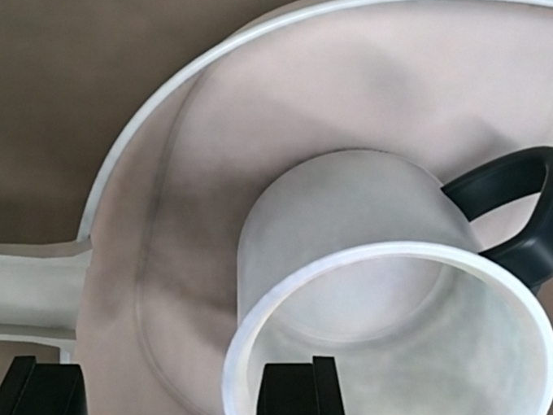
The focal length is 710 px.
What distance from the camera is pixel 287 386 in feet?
0.48

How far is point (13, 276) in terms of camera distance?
0.656 ft

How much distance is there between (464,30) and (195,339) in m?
0.16

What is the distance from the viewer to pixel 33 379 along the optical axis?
0.15 m

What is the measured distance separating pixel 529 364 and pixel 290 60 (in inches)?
4.88

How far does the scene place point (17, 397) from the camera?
0.14m

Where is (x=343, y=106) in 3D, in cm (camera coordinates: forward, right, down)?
(25.4, 2.4, -3.6)

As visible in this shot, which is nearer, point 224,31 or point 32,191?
point 224,31

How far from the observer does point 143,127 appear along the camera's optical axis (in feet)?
0.68

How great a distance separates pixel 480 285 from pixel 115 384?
13.8cm

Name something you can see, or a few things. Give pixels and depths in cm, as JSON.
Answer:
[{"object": "white cup", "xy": [424, 334], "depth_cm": 28.0}]

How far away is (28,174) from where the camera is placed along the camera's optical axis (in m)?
0.26

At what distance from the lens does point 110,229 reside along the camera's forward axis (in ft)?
0.74

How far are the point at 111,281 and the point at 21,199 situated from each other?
0.05 metres

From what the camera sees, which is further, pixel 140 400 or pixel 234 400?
pixel 140 400

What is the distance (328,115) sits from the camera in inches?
10.05

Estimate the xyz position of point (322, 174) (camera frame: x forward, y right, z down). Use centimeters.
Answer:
(24.2, 1.5, -1.1)

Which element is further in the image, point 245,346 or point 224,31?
point 224,31
